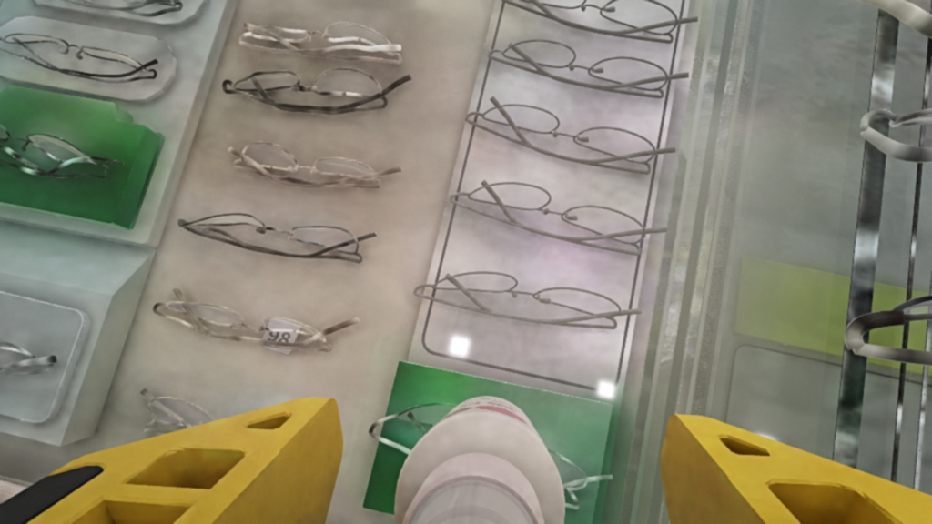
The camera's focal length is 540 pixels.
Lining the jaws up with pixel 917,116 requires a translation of 11.6 centimeters right and 3.2 centimeters up.
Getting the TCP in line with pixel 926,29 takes 13.0 centimeters right and 5.2 centimeters up.
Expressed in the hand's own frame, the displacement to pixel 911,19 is 12.5 centimeters right, 5.4 centimeters up and 12.6 centimeters forward.
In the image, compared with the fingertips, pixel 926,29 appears higher.
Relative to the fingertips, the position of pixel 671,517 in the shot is lower.
